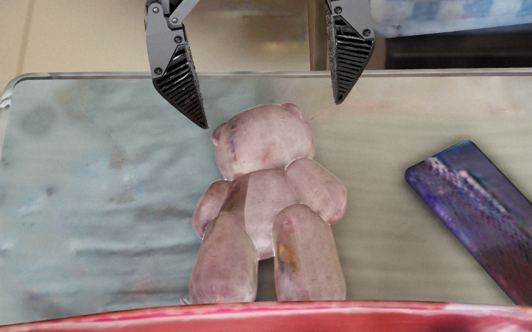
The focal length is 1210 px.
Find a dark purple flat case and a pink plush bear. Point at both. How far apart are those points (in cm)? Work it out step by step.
Dark purple flat case: at (452, 196), depth ≈ 80.0 cm
Pink plush bear: at (240, 232), depth ≈ 74.5 cm
Difference in the image plane ≈ 14.1 cm
Depth difference = 80.0 - 74.5 = 5.5 cm
Total distance = √(difference in the image plane² + depth difference²) = √(14.1² + 5.5²) = 15.1 cm
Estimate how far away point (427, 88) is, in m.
0.877
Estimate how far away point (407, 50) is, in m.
0.924
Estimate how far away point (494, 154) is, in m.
0.836
